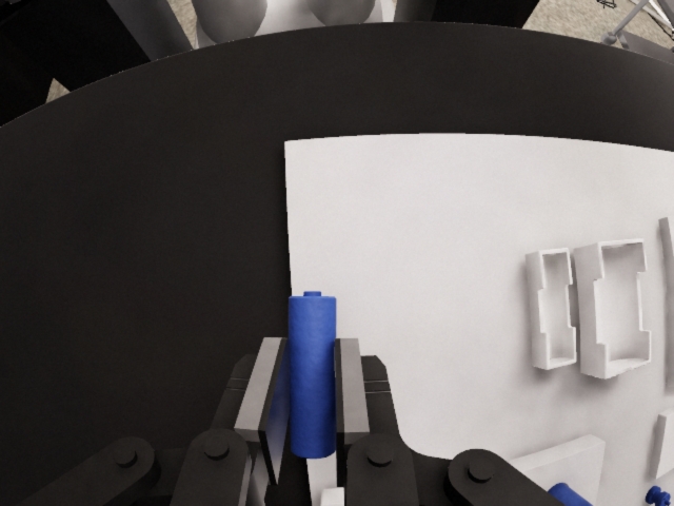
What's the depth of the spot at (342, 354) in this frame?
Roughly 0.088 m.
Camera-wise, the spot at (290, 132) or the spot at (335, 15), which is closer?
The spot at (290, 132).
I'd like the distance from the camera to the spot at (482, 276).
Roughly 0.152 m.
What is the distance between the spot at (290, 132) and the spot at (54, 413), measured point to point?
Roughly 0.218 m.
